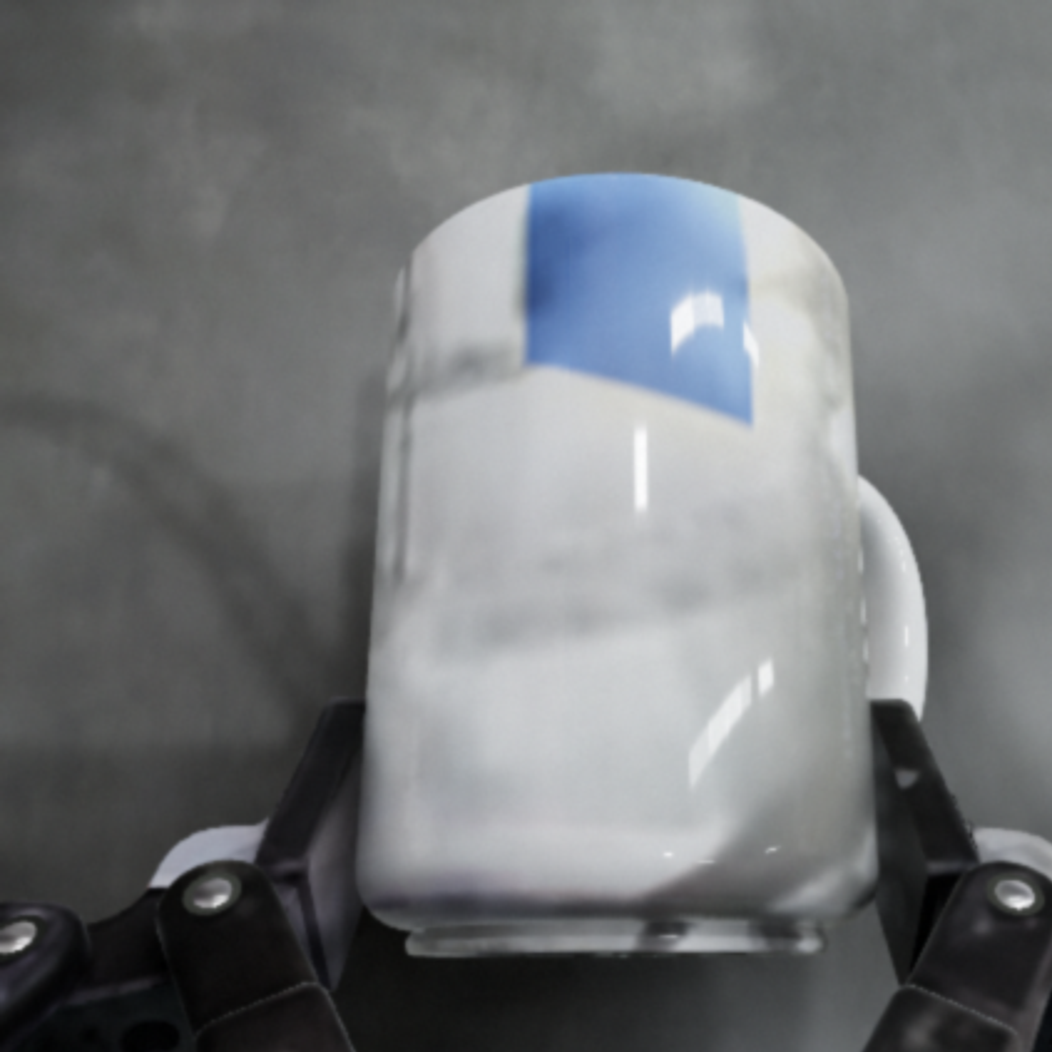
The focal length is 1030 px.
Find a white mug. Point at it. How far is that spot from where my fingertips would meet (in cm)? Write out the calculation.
Where the fingertips would meet: pixel (620, 717), depth ≈ 16.2 cm
White mug: pixel (588, 560), depth ≈ 12.1 cm
Forward = object depth - fingertip depth = 12.1 - 16.2 = -4.1 cm
Right of the fingertips ≈ -0.3 cm
Down from the fingertips ≈ -2.2 cm
Straight-line distance = √(forward² + right² + down²) = √((-4.1)² + (-0.3)² + (-2.2)²) = 4.7 cm
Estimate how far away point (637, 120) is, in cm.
24.4
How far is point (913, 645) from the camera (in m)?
0.19
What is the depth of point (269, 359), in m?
0.21
